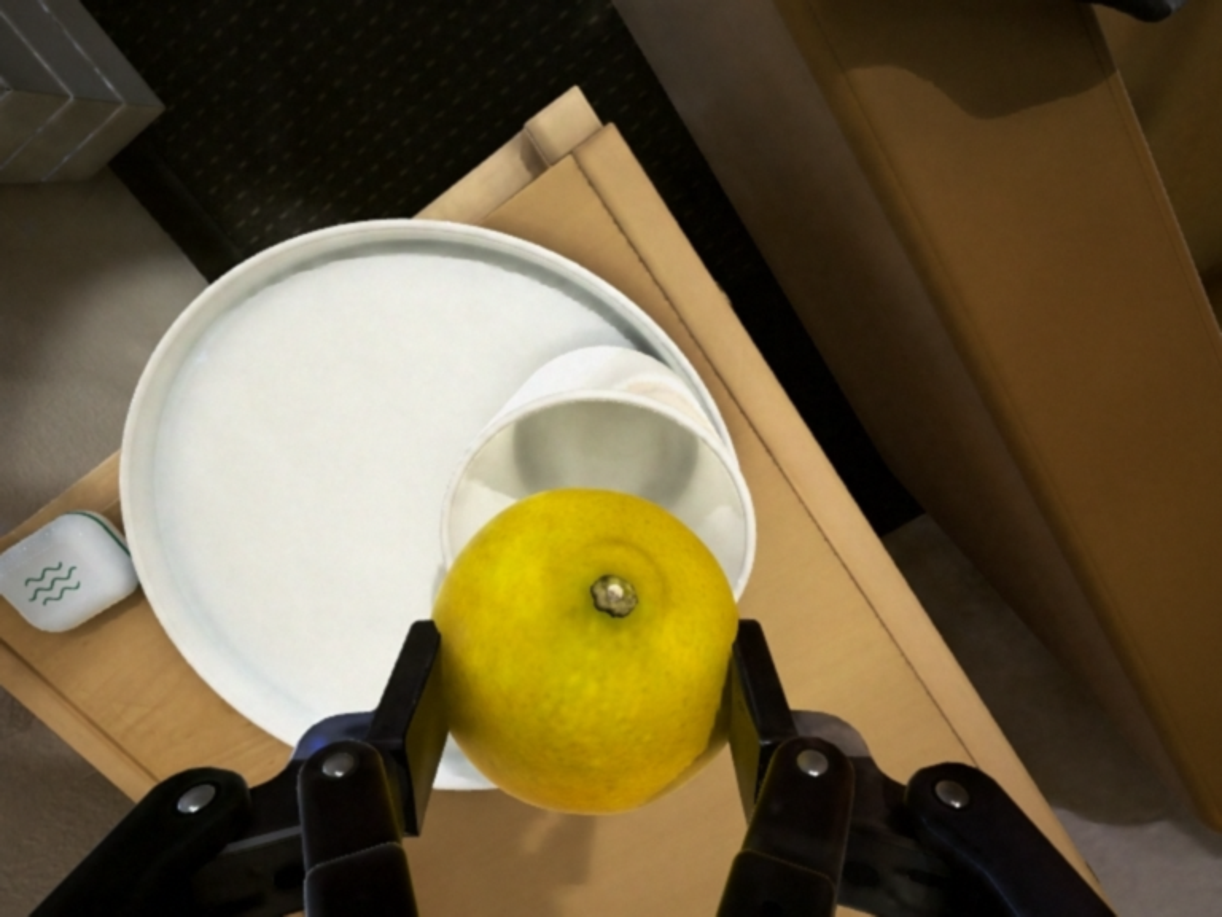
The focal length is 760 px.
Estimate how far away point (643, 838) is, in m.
0.402
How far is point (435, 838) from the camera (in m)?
0.406
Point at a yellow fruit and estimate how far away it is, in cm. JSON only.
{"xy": [567, 607], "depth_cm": 13.1}
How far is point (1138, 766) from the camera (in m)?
0.574
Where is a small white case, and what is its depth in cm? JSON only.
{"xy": [96, 558], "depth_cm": 32.7}
